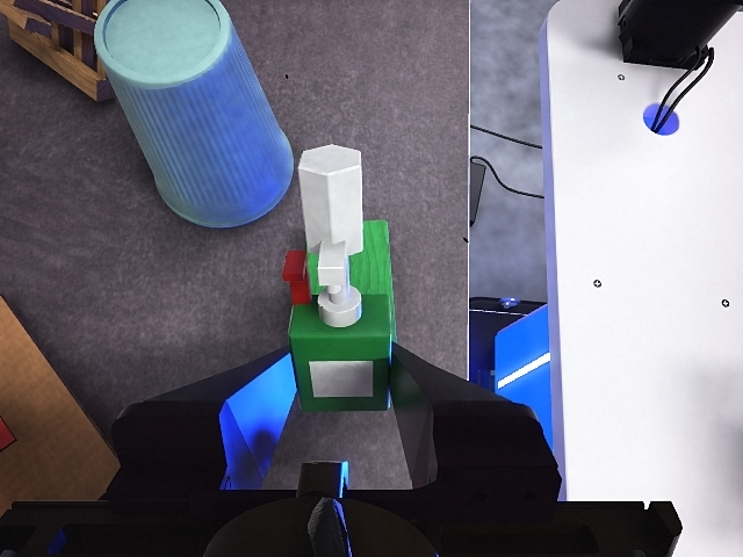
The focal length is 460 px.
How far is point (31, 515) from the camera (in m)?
0.121
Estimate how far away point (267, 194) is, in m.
0.272
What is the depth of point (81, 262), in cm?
26.9
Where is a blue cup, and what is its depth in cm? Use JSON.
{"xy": [217, 91], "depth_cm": 19.7}
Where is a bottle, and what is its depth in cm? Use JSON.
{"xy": [326, 325], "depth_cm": 16.9}
